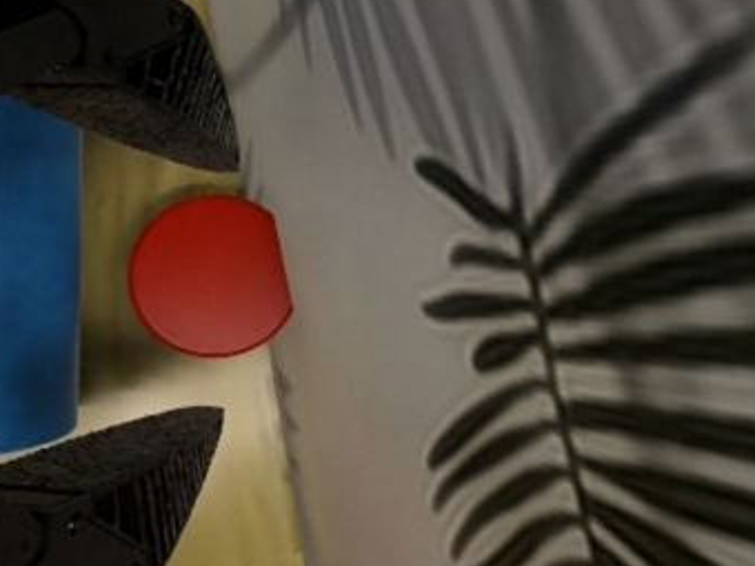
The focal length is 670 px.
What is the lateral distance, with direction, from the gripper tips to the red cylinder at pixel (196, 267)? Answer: Left by 18 mm
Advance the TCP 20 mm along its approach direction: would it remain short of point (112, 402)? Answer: Yes
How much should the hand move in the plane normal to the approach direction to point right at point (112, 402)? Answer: Left by 59 mm, down by 40 mm
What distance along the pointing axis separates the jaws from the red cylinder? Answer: 15 mm
